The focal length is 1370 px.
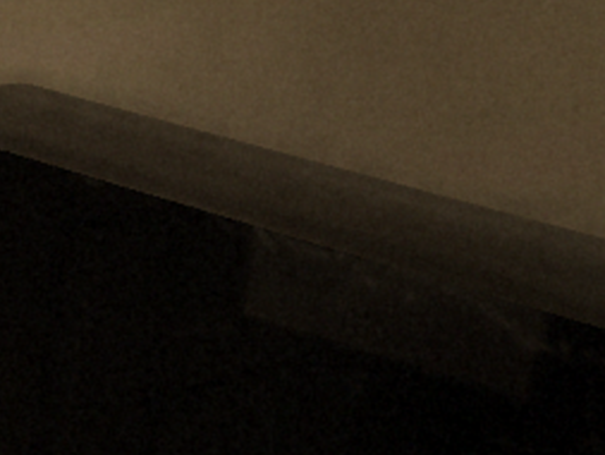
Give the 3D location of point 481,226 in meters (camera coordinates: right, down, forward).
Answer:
(0.020, 0.000, 0.149)

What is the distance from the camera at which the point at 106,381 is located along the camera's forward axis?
181 millimetres

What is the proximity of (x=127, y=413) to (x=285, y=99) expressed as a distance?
4.7 centimetres

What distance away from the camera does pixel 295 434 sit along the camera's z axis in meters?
0.165

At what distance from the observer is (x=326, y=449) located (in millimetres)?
163

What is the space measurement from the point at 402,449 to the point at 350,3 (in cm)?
5.2

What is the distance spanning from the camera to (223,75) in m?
0.170

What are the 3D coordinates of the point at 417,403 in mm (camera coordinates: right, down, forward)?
(13, 20, 156)

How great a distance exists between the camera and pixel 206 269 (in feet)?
0.556

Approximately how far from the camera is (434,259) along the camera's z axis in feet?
0.499

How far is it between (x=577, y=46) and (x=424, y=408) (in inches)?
1.74

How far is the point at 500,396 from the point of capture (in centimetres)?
15.0

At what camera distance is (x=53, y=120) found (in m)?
0.180

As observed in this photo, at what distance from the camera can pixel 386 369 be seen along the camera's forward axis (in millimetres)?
157

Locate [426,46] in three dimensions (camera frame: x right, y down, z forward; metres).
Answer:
(0.014, -0.020, 0.154)
